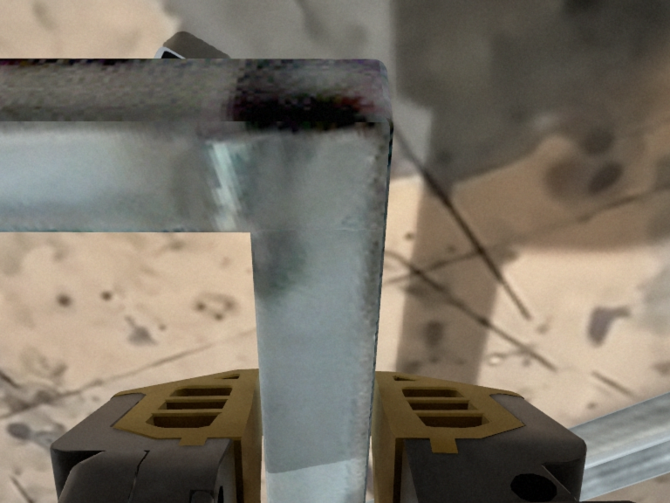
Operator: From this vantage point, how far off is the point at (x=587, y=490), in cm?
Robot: 30.8 cm.
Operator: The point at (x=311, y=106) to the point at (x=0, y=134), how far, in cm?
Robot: 4.5 cm.
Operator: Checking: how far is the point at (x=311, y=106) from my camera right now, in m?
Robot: 0.121 m.
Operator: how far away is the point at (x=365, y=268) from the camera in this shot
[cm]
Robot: 13.7 cm.
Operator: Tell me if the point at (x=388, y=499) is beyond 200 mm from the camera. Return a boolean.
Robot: False
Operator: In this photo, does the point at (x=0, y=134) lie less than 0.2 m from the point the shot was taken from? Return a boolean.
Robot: True
